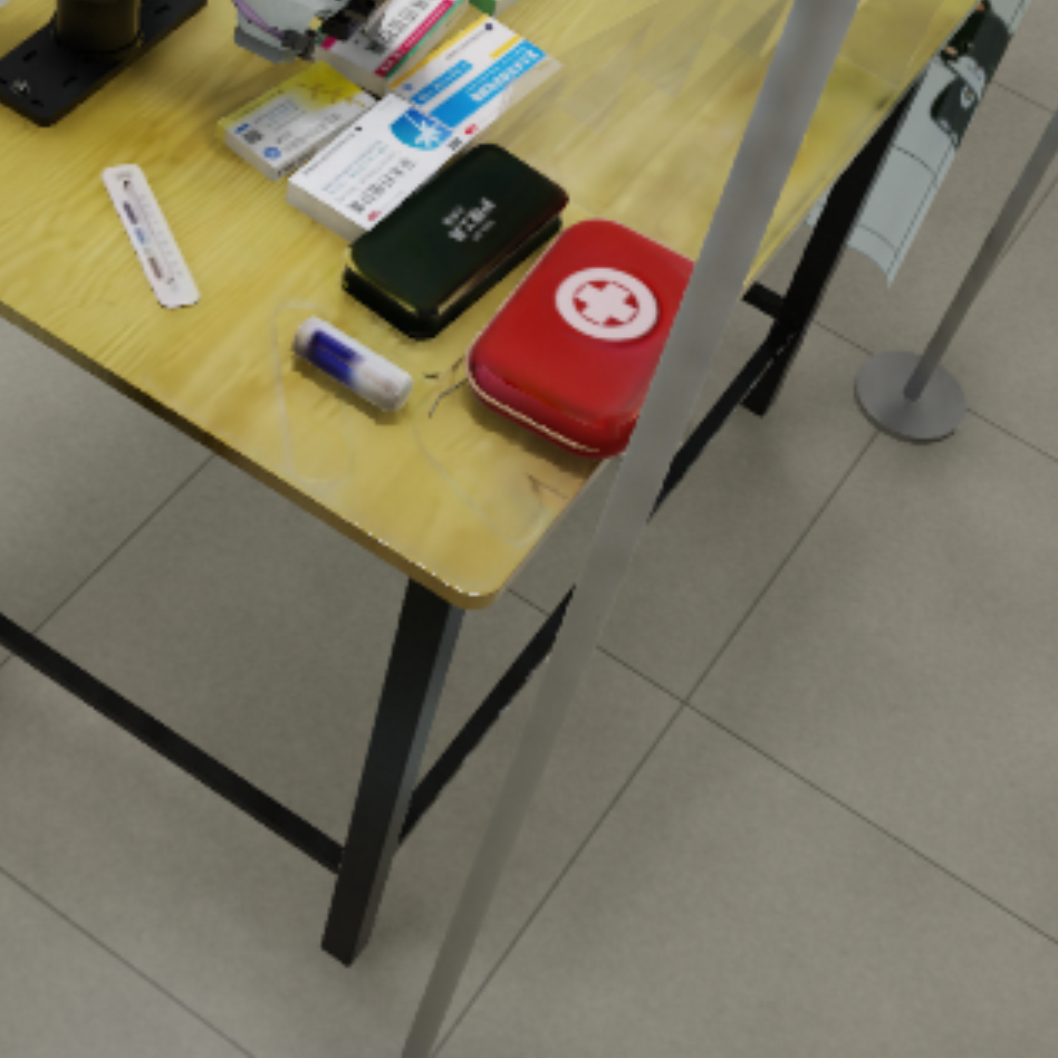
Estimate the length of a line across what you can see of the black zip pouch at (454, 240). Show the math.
True span ≈ 8.9 cm
Edges: (415, 194), (494, 287)
Apparent span = √((494 - 415)² + (287 - 194)²) = 122 px
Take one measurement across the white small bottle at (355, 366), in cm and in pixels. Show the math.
True span ≈ 8.9 cm
Edges: (298, 330), (407, 399)
Apparent span = √((407 - 298)² + (399 - 330)²) = 129 px
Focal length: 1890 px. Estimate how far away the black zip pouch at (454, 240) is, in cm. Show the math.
Distance from the camera = focal length · true span / apparent span = 1890 · 8.9 / 122 = 137.9 cm
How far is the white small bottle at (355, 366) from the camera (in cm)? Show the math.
Distance from the camera = focal length · true span / apparent span = 1890 · 8.9 / 129 = 130.4 cm
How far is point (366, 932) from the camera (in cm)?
180.6
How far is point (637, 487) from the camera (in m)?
0.89
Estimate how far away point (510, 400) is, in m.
1.27
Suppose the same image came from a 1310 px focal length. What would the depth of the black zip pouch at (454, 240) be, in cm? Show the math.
Distance from the camera = focal length · true span / apparent span = 1310 · 8.9 / 122 = 95.6 cm
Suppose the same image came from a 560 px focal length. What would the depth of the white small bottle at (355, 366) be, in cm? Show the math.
Distance from the camera = focal length · true span / apparent span = 560 · 8.9 / 129 = 38.6 cm
